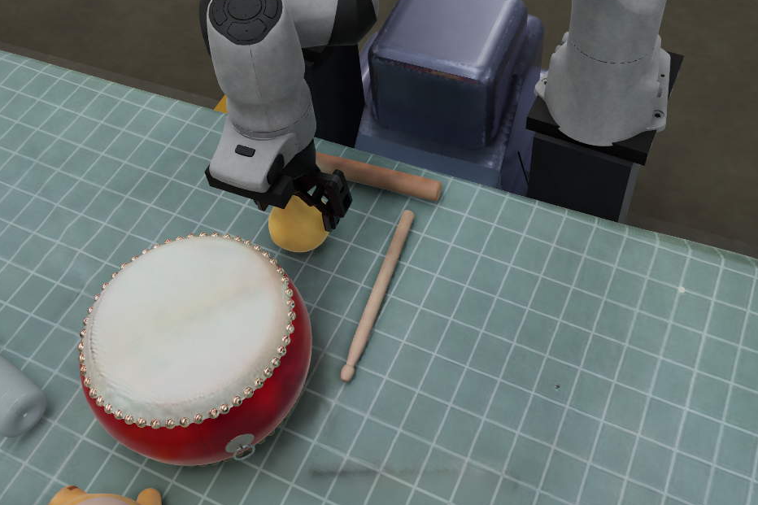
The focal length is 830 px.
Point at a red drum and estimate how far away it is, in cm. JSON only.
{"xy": [208, 328], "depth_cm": 84.5}
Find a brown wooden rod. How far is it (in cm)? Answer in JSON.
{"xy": [357, 173], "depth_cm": 110.7}
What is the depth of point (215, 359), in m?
0.82
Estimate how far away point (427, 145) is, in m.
1.36
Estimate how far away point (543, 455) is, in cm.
88.0
